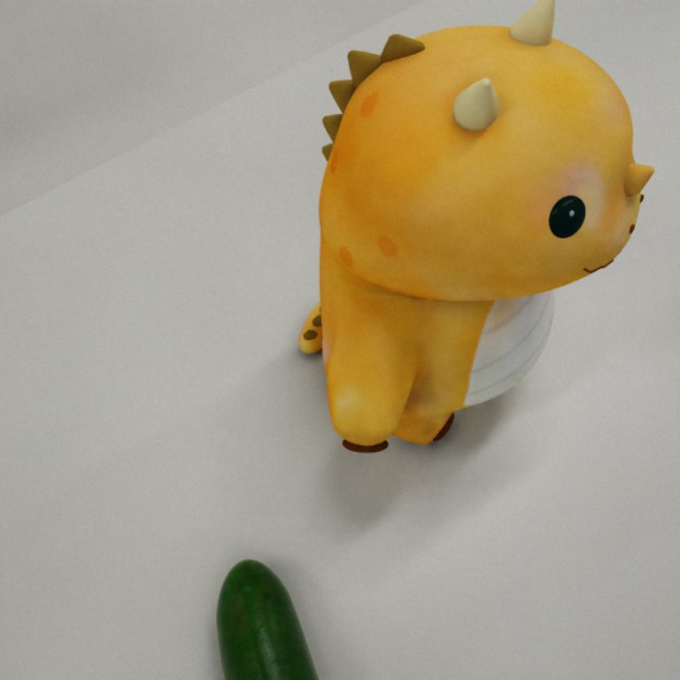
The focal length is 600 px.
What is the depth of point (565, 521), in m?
0.352
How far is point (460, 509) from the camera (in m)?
0.358
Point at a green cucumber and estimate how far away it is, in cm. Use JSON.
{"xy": [248, 638], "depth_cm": 29.0}
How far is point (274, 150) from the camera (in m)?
0.496
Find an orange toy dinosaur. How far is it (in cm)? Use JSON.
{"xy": [440, 325], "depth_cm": 28.9}
